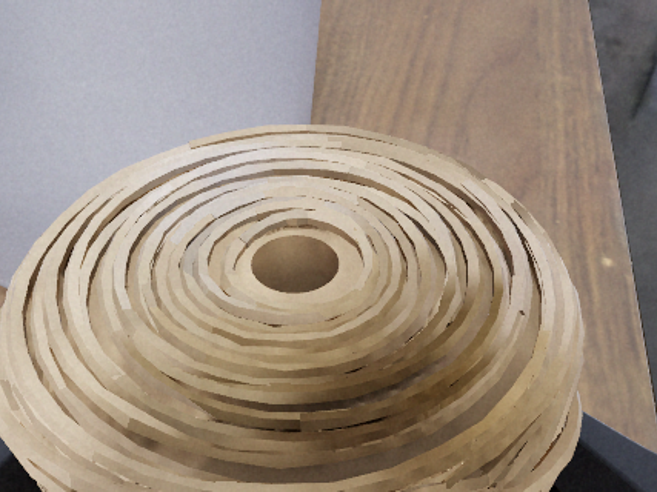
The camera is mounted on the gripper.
Distance of the surface at (637, 269) from the lens (cm)?
It's about 94.3 cm away.

Distance of the surface at (488, 332) from the lens (cm)?
It's about 7.0 cm away.

Distance of the surface at (190, 226) from the lens (cm)?
It's about 8.0 cm away.

Distance of the surface at (211, 322) from the lens (cm)?
It's about 6.9 cm away.

